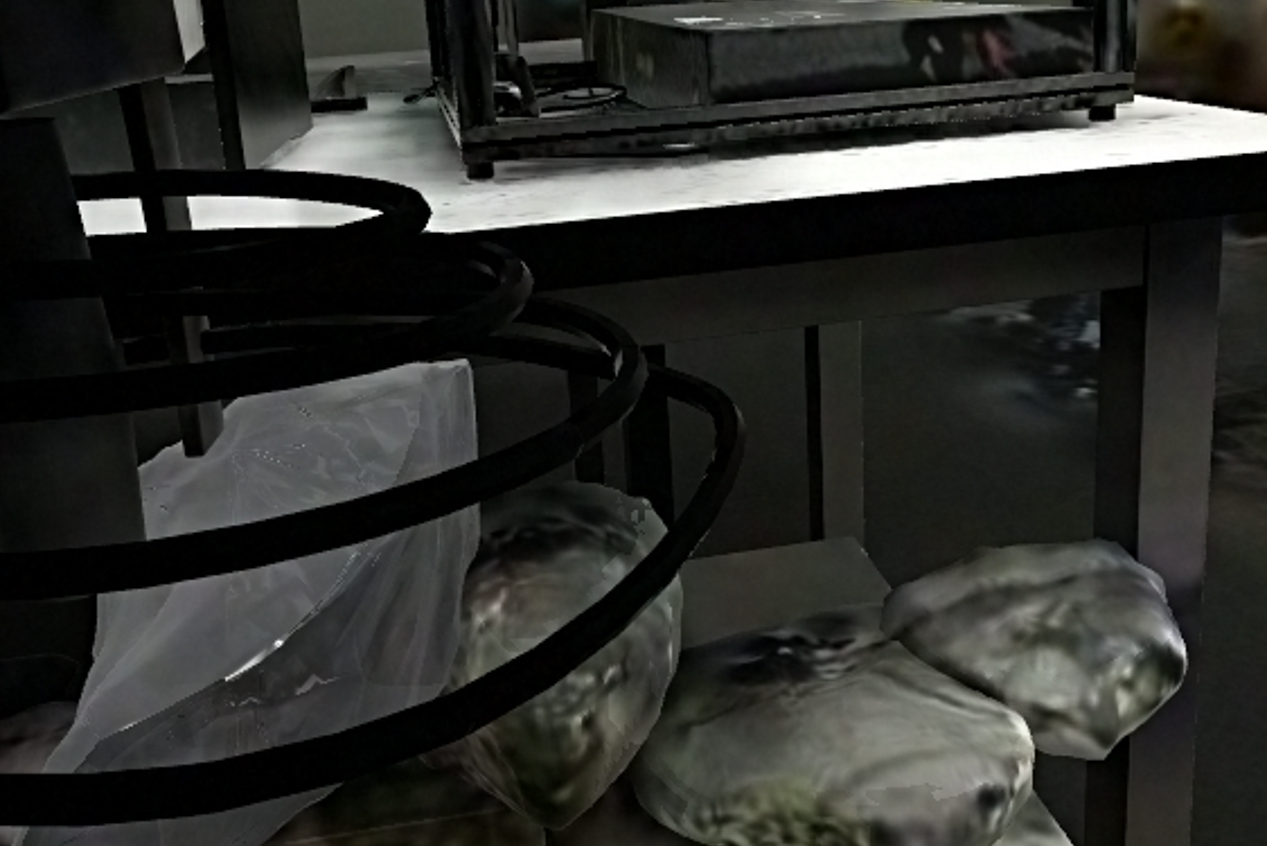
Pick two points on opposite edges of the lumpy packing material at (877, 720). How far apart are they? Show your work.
Actual span ~ 42.4 cm
Endpoints: (421, 761), (1174, 694)
Span in pixels = sqrt((1174 - 421)**2 + (761 - 694)**2) = 756 px
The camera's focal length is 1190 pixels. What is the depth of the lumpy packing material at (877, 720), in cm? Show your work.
Depth = focal length * actual span / span in pixels = 1190 * 42.4 / 756 = 66.7 cm
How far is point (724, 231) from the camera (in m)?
0.553
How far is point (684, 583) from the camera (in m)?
0.968
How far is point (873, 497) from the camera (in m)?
2.132
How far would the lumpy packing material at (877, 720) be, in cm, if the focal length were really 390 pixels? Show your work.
Depth = focal length * actual span / span in pixels = 390 * 42.4 / 756 = 21.9 cm
